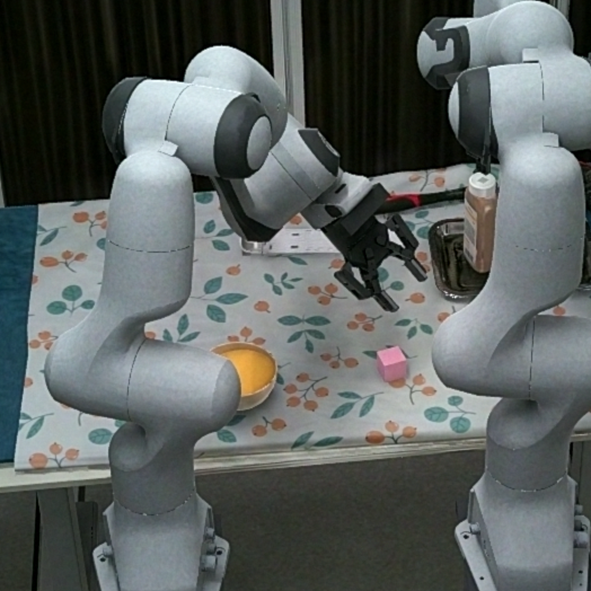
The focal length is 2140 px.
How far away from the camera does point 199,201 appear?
3.548 meters

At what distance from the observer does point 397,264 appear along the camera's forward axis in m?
3.413

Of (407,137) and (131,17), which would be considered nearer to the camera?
(131,17)

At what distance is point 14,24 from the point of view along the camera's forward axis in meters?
3.479

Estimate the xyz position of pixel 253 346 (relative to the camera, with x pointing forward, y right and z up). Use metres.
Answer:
(3.206, -0.063, -0.077)

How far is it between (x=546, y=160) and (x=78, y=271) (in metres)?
1.087

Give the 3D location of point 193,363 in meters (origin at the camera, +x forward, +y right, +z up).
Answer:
(2.677, -0.127, -0.085)

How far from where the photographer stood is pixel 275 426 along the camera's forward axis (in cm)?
315.2

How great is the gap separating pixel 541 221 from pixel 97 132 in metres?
1.234

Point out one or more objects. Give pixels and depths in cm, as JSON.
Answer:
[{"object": "pink cube", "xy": [387, 363], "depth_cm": 319.1}]

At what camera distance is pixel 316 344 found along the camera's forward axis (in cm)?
328.1

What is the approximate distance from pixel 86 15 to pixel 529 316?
3.708 ft

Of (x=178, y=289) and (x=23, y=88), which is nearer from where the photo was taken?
(x=178, y=289)

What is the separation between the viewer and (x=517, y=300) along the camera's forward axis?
8.653ft

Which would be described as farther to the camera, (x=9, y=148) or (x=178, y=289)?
(x=9, y=148)

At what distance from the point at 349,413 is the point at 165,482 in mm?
461

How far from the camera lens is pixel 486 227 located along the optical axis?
3.320 metres

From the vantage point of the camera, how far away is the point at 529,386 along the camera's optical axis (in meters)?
2.704
